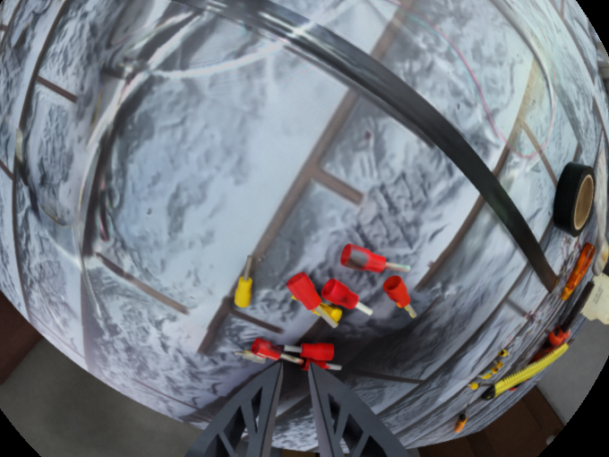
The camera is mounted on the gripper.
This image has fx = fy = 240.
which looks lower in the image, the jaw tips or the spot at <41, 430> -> The spot at <41, 430> is lower in the image.
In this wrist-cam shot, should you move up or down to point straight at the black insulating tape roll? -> Head up to aim at the black insulating tape roll.
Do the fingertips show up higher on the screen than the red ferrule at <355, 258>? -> No.
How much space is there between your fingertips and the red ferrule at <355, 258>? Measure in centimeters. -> Looks like 6.0 cm.
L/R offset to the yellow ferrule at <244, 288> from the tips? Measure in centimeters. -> Looks like 2.3 cm left.
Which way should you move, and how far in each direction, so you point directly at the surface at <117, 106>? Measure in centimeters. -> The offset is 8.2 cm left and 11.9 cm up.
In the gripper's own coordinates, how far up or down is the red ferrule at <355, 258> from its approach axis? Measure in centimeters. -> The up/down offset of the red ferrule at <355, 258> from the tool axis, in the end effector's frame, is 5.0 cm up.
